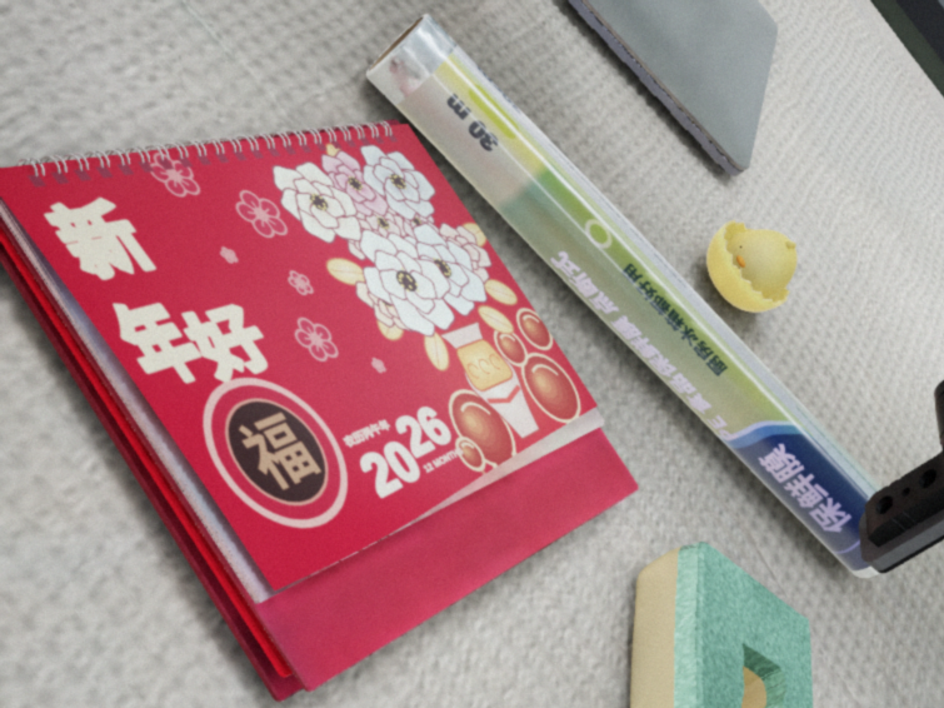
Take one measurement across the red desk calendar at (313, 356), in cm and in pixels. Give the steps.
Real size: about 16.7 cm
Edge pixels: (179, 142), (464, 597)
Size in the image = sqrt((464 - 179)^2 + (597 - 142)^2) = 537 px
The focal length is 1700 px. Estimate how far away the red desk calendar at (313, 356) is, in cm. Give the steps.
Depth = focal length * real size / size in the image = 1700 * 16.7 / 537 = 52.9 cm
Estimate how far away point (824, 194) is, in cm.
98.7
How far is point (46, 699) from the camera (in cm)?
40.9
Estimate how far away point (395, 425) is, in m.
0.53
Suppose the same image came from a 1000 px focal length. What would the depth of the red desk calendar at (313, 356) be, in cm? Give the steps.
Depth = focal length * real size / size in the image = 1000 * 16.7 / 537 = 31.1 cm
